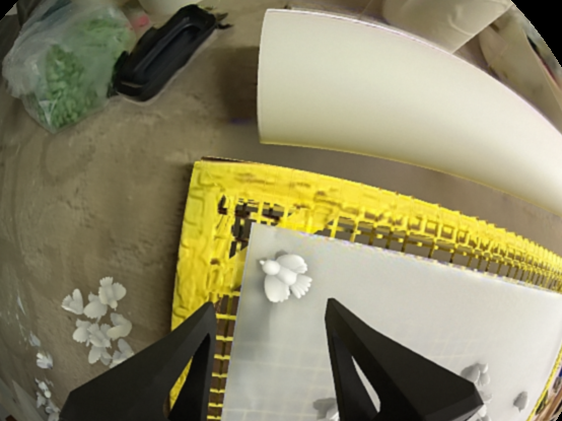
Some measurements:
Prompt: Checking alignment with the black moulded tray near (151, 66): does the arm go left or right?
Response: left

Prompt: How far up or down in the gripper frame must the TCP shift to be aligned with the paper roll near (378, 106)? Report lengths in cm.
Response: up 9 cm

Prompt: Depth reading at the black moulded tray near (151, 66)? Report lengths in cm.
Response: around 18 cm

Prompt: What forward advance puts the fingertips level with the paper roll near (378, 106)? Report lengths in cm.
Response: around 4 cm

Prompt: which way to nudge the arm for the spot at pixel (133, 41), left or right
Response: left

